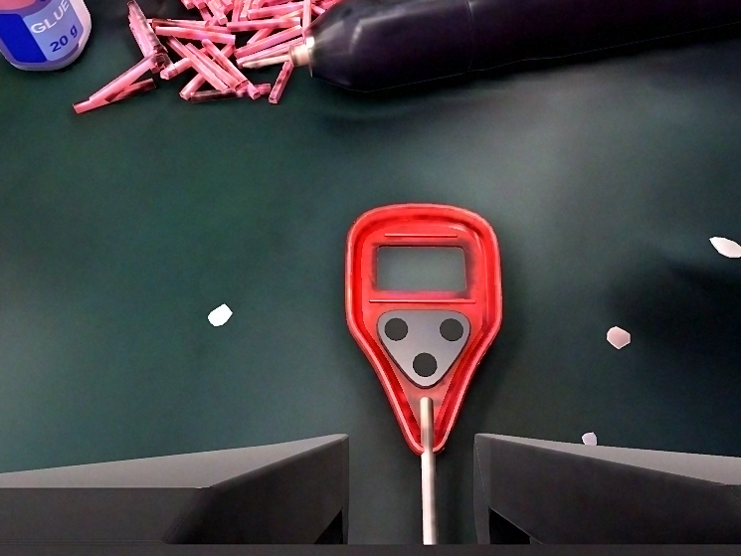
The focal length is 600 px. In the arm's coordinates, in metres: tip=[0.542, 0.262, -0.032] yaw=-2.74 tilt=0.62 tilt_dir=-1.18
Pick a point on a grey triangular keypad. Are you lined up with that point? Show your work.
Grey triangular keypad: pixel (424, 343)
Going straight down, the gripper lands at: (401, 507)
Offset right in the image: about 0.007 m
Offset up in the image: about 0.038 m
Image right, in the arm's axes = (cos(yaw), sin(yaw)) = (cos(-2.74), sin(-2.74)) = (-0.920, -0.391)
Image up, in the arm's axes = (-sin(yaw), cos(yaw)) = (0.391, -0.920)
Move = offset right * image right + offset up * image up = 0.007 * (-0.920, -0.391) + 0.038 * (0.391, -0.920) = (0.008, -0.038) m
Target = tip + move = (0.542, 0.262) + (0.008, -0.038) = (0.550, 0.224) m
Length of the move = sqrt(0.008^2 + (-0.038)^2) = 0.039 m
Lined up (within 0.02 m)? 0.039 >= 0.02, so no
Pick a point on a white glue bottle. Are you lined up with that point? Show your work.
White glue bottle: pixel (36, 31)
Going straight down, the gripper lands at: (401, 507)
Offset right in the image: about -0.124 m
Offset up in the image: about 0.143 m
Image right, in the arm's axes = (cos(yaw), sin(yaw)) = (cos(-2.74), sin(-2.74)) = (-0.920, -0.391)
Image up, in the arm's axes = (-sin(yaw), cos(yaw)) = (0.391, -0.920)
Move = offset right * image right + offset up * image up = -0.124 * (-0.920, -0.391) + 0.143 * (0.391, -0.920) = (0.170, -0.083) m
Target = tip + move = (0.542, 0.262) + (0.170, -0.083) = (0.712, 0.179) m
Length of the move = sqrt(0.170^2 + (-0.083)^2) = 0.189 m
Lined up (within 0.02 m)? 0.189 >= 0.02, so no
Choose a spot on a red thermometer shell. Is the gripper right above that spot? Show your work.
Red thermometer shell: pixel (466, 274)
Going straight down, the gripper lands at: (401, 507)
Offset right in the image: about 0.020 m
Offset up in the image: about 0.060 m
Image right, in the arm's axes = (cos(yaw), sin(yaw)) = (cos(-2.74), sin(-2.74)) = (-0.920, -0.391)
Image up, in the arm's axes = (-sin(yaw), cos(yaw)) = (0.391, -0.920)
Move = offset right * image right + offset up * image up = 0.020 * (-0.920, -0.391) + 0.060 * (0.391, -0.920) = (0.005, -0.063) m
Target = tip + move = (0.542, 0.262) + (0.005, -0.063) = (0.547, 0.199) m
Length of the move = sqrt(0.005^2 + (-0.063)^2) = 0.063 m
Lined up (within 0.02 m)? 0.063 >= 0.02, so no
